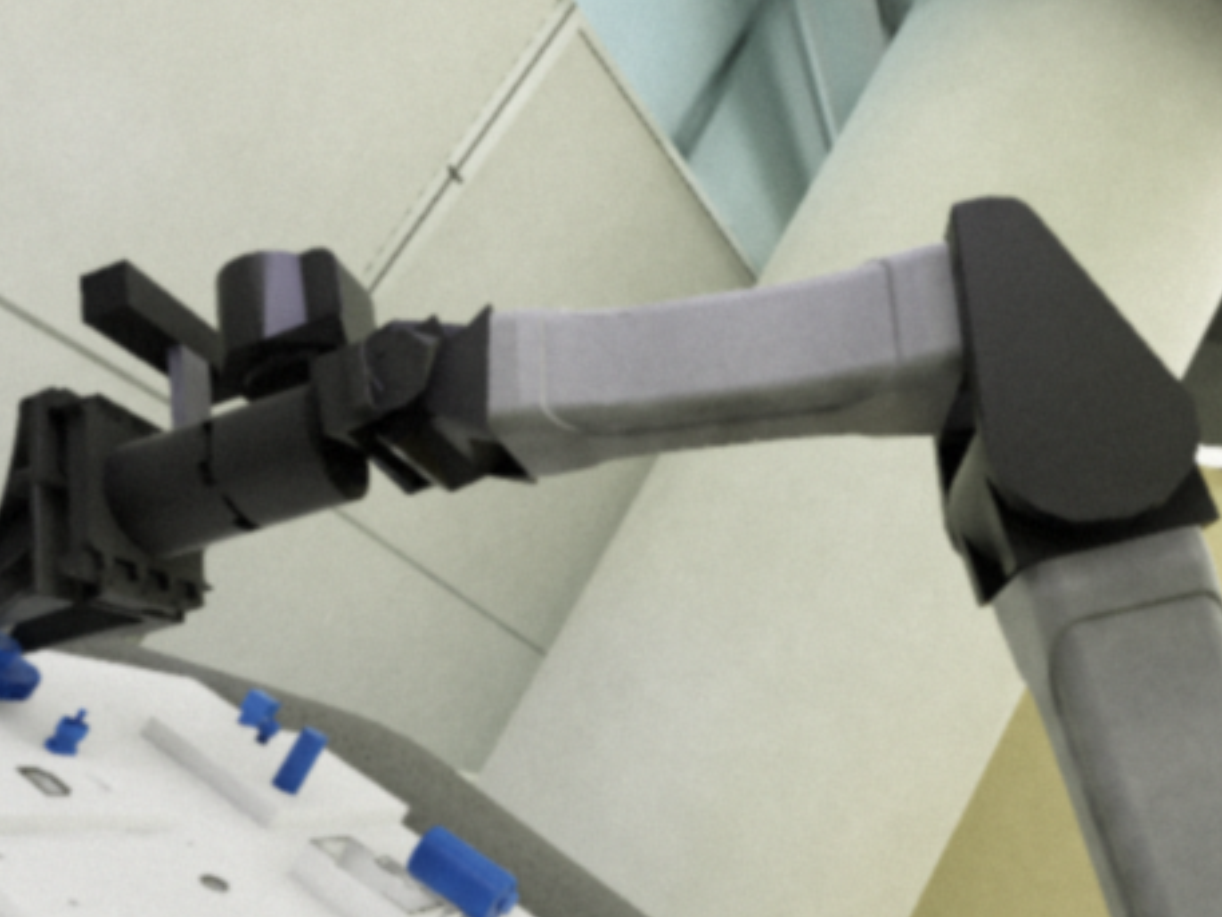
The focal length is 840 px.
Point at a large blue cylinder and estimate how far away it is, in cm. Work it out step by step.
Location: (455, 878)
Edge pixels: (417, 845), (504, 907)
Span in pixels = √((504 - 417)² + (907 - 845)²) = 107 px
Actual span ≈ 6.2 cm
Depth = focal length × actual span / span in pixels = 840 × 6.2 / 107 = 48.7 cm
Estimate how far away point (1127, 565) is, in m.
0.270
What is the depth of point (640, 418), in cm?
33.7
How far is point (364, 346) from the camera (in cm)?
35.0
